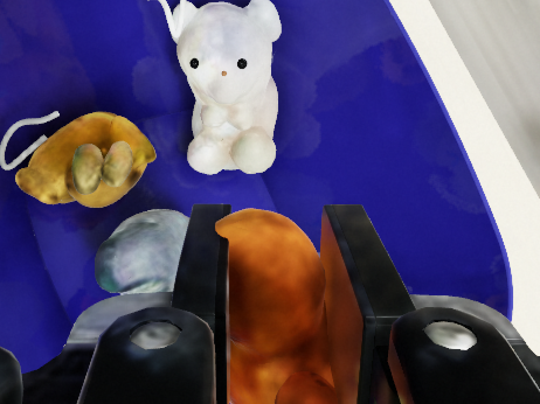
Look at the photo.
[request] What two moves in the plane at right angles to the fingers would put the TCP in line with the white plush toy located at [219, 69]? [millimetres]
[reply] 14 left and 15 up
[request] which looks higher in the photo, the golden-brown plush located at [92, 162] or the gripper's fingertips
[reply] the golden-brown plush located at [92, 162]
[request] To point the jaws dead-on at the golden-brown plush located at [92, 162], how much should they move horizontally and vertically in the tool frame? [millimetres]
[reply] 57 left and 12 down
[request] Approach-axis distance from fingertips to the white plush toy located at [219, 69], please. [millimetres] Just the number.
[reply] 128
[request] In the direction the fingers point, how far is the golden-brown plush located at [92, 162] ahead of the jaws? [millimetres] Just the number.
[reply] 95
